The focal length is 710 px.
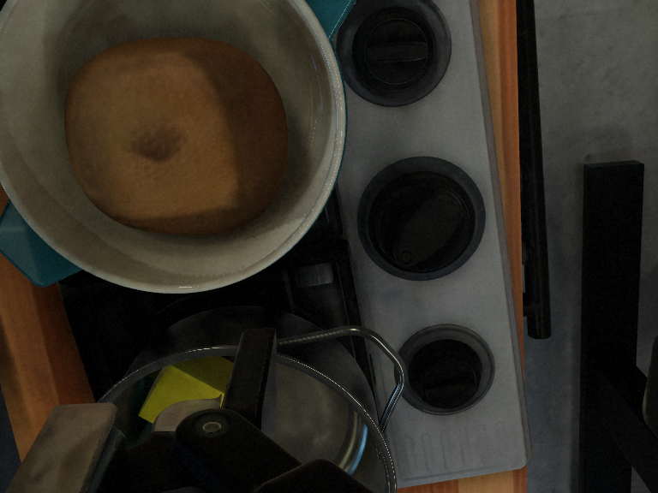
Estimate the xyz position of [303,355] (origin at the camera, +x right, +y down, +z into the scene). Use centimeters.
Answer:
(-1.0, 4.3, 27.9)

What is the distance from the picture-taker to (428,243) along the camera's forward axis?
0.32 metres

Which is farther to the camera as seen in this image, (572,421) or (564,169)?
(572,421)

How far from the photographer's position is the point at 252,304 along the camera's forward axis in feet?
1.09

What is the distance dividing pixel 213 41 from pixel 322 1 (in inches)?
1.88

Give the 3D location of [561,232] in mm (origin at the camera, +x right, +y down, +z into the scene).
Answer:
(313, -19, 951)

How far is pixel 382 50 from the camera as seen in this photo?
0.29 metres

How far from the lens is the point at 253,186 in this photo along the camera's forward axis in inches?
10.24

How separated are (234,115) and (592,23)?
0.75 m

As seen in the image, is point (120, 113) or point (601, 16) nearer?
point (120, 113)

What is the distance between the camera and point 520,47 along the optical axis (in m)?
0.38

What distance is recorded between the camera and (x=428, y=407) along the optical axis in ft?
1.19

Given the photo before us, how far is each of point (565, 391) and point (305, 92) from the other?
856mm

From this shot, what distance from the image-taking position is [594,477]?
101.1 cm

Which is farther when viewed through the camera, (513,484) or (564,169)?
(564,169)

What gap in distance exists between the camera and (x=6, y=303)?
0.36 m

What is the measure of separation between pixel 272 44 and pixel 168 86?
6.0 cm
